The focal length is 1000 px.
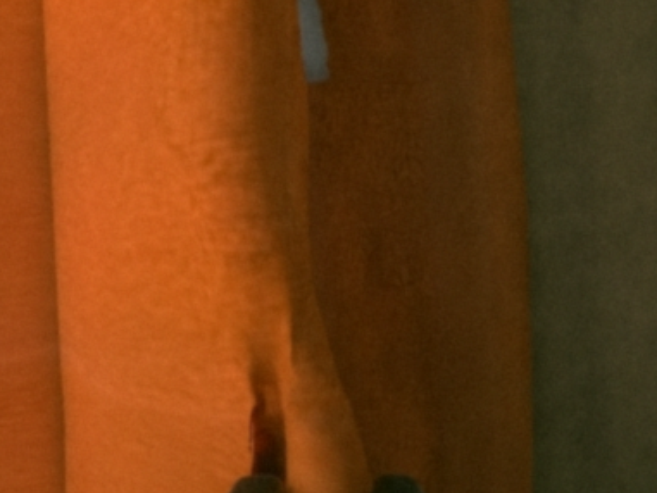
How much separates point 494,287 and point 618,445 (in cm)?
4.1

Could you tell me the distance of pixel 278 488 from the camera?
0.367ft

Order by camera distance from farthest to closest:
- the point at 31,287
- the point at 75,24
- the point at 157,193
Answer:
the point at 31,287 → the point at 75,24 → the point at 157,193

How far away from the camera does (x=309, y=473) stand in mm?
109

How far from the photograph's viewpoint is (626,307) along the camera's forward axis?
0.198 meters

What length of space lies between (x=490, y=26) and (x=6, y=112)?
0.096 m

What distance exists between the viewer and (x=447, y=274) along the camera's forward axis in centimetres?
19.8

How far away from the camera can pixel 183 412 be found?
0.138m

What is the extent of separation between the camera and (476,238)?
0.641 feet

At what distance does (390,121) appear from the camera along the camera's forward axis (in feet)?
0.648

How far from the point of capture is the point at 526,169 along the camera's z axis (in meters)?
0.200

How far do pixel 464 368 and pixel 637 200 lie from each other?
1.86 inches

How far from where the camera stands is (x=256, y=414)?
0.400 feet

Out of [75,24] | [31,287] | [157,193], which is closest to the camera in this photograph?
[157,193]

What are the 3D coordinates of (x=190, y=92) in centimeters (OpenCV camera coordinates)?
(-1.7, -1.9, 12.1)

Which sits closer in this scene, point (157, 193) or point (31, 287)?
point (157, 193)

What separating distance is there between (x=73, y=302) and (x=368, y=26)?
7.8 cm

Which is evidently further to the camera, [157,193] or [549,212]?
[549,212]

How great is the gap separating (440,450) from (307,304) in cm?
9.2

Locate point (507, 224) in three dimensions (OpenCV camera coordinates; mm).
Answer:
(35, -4, 197)

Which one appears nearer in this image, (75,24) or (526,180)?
(75,24)

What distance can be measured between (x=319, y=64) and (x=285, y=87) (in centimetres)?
8.1

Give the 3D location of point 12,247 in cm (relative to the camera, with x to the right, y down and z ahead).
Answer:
(-6.1, 0.0, 19.3)
